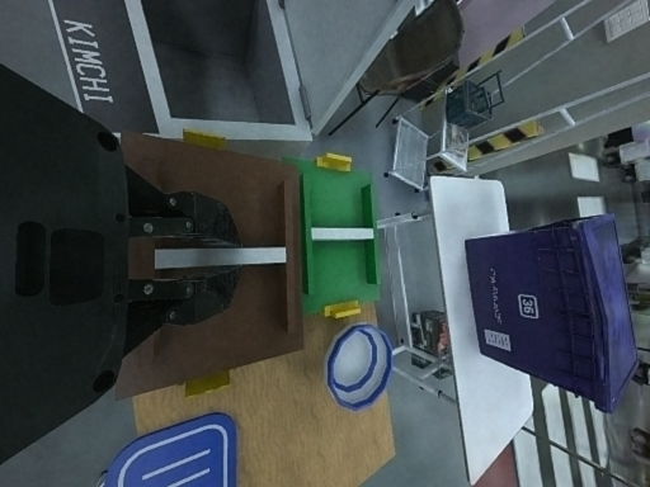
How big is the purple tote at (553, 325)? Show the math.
Physical size ~ 50.8 cm
Edges: (537, 227), (565, 390)
Size in pixels = sqrt((565 - 537)**2 + (390 - 227)**2) = 165 px
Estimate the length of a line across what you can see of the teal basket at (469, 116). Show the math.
Physical size ~ 29.8 cm
Edges: (469, 80), (482, 124)
Size in pixels = sqrt((482 - 469)**2 + (124 - 80)**2) = 46 px
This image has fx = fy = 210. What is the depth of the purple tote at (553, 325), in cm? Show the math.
Depth = focal length * physical size / size in pixels = 210 * 50.8 / 165 = 64.7 cm
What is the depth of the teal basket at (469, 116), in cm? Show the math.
Depth = focal length * physical size / size in pixels = 210 * 29.8 / 46 = 136.0 cm
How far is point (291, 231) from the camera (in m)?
0.207
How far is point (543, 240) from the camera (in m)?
0.640
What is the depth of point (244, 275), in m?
0.205
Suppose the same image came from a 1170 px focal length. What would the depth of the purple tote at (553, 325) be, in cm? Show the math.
Depth = focal length * physical size / size in pixels = 1170 * 50.8 / 165 = 360.2 cm
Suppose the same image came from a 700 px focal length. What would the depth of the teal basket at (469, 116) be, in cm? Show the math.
Depth = focal length * physical size / size in pixels = 700 * 29.8 / 46 = 453.5 cm
